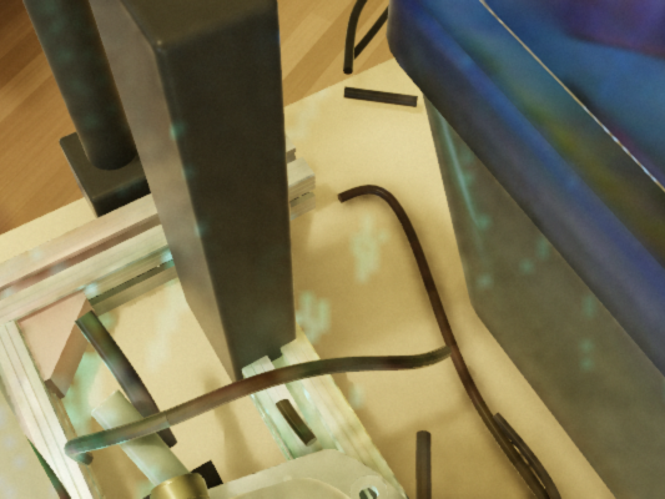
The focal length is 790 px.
**Tell me whether pixel (6, 310) is closer to the camera than pixel (130, 112).
[A] No [B] Yes**
[A]

**Pixel (107, 53) vs pixel (372, 44), which is nearer the lens?
[A] pixel (372, 44) [B] pixel (107, 53)**
[B]

**does pixel (451, 408) exceed 24 centimetres in distance from the camera
[A] Yes [B] No**
[A]

